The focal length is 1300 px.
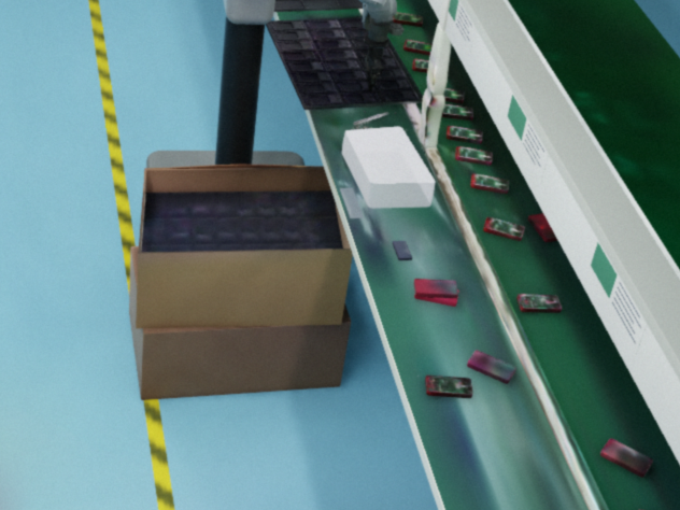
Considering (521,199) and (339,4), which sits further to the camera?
(339,4)

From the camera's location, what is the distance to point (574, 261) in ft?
10.178

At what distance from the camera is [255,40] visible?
4215mm

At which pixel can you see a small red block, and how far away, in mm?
[625, 461], 3190 mm

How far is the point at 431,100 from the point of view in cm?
406.0

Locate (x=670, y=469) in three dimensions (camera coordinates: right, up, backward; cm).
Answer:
(81.4, -52.8, -320.6)

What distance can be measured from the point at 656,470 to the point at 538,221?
3.218 ft

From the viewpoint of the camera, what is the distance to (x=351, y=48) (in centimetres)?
458.1

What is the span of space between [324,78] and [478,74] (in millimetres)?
854

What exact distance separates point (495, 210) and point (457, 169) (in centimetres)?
22.4

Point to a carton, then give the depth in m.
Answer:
(263, 357), 4.162 m

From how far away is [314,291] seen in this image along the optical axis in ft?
13.190

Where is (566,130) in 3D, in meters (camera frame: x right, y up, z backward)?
(0.442, 0.243, -2.540)

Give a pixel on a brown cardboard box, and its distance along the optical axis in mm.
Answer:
(302, 283), 3993 mm

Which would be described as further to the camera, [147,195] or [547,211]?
[147,195]

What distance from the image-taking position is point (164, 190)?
13.793 feet

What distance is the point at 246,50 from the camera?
4224mm

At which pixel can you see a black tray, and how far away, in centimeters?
(303, 22), 470.0 centimeters

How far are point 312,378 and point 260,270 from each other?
20.22 inches

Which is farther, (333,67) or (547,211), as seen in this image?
(333,67)

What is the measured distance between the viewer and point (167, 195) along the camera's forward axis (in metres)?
4.193
